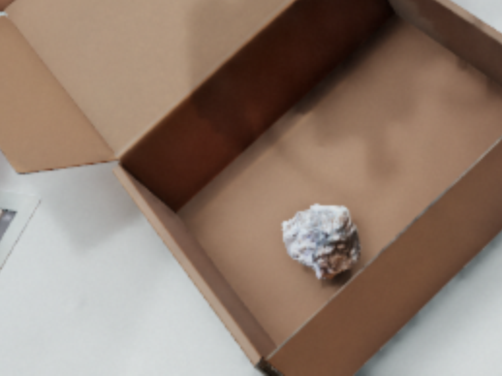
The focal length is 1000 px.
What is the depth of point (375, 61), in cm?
64.1
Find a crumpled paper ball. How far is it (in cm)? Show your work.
Location: (322, 243)
Edge pixels: (290, 257), (354, 225)
Apparent size = √((354 − 290)² + (257 − 225)²) = 72 px
Actual size ≈ 3.9 cm
Distance from the camera = focal length × actual size / apparent size = 1000 × 3.9 / 72 = 54.2 cm
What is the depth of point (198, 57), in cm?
61.9
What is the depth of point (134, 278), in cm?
62.0
